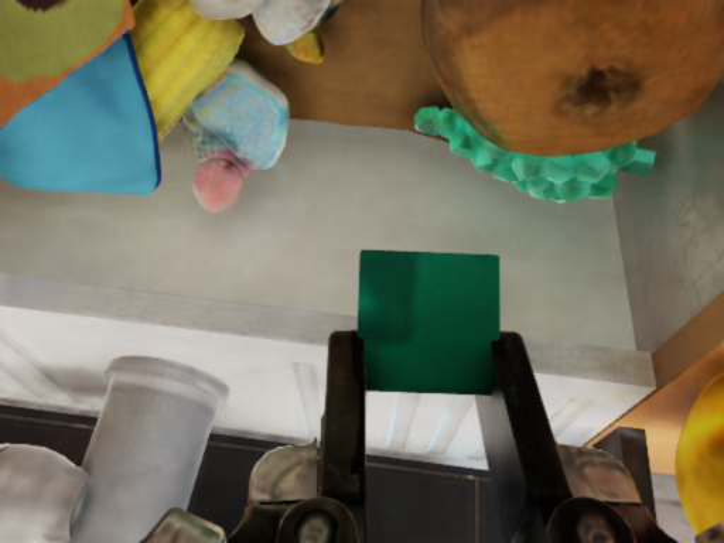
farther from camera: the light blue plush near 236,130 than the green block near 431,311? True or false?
true
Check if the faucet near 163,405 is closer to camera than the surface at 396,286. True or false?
false
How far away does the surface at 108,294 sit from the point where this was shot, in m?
around 0.176 meters
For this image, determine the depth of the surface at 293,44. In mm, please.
around 167 millimeters
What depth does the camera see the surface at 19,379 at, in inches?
around 9.4 inches
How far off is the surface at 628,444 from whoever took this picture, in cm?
around 18.8 centimeters
